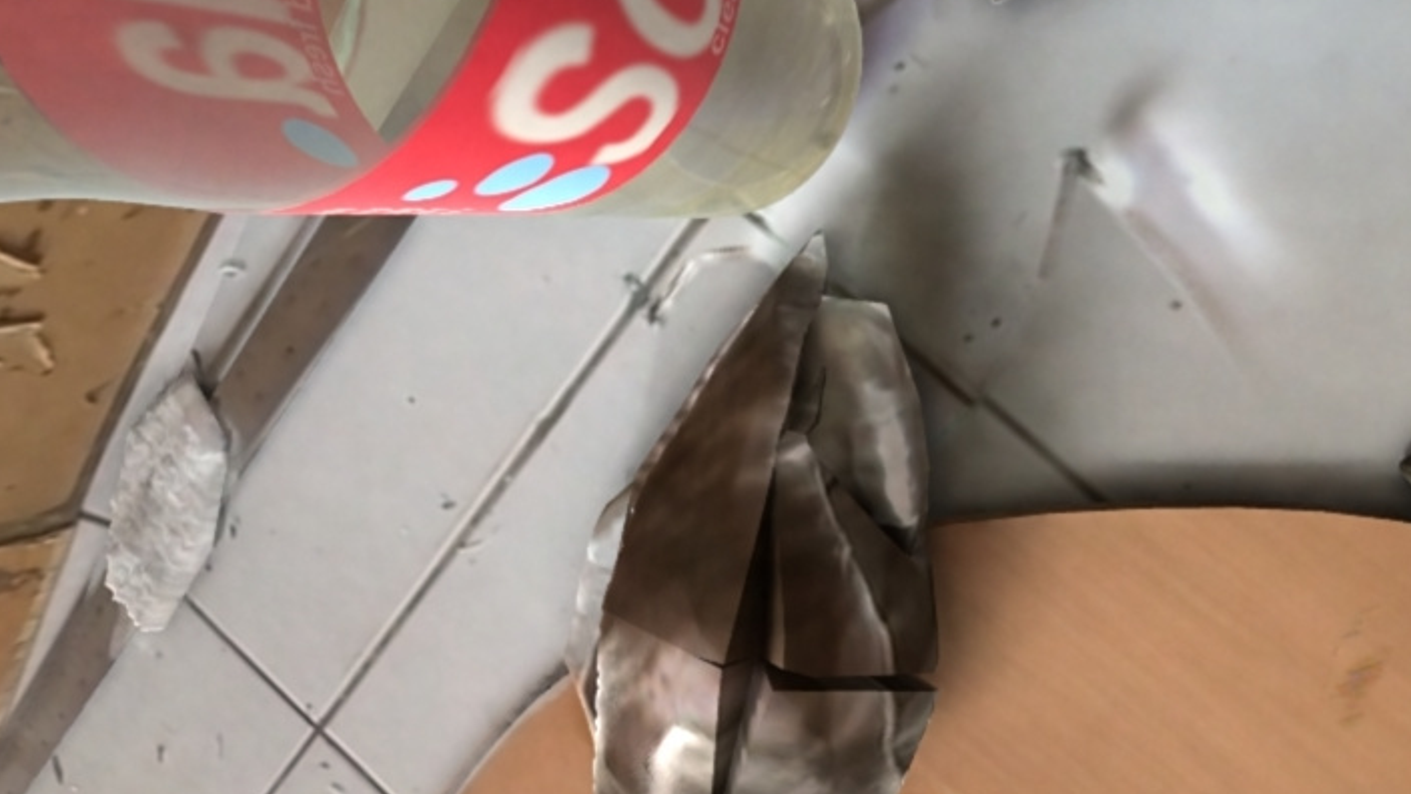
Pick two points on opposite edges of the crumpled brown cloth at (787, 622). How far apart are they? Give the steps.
Real span ~ 12.1 cm
Endpoints: (569, 634), (935, 614)
Apparent span = sqrt((935 - 569)**2 + (634 - 614)**2) = 367 px
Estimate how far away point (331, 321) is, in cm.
30.6
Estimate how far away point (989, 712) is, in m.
0.26
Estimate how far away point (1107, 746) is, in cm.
24.9
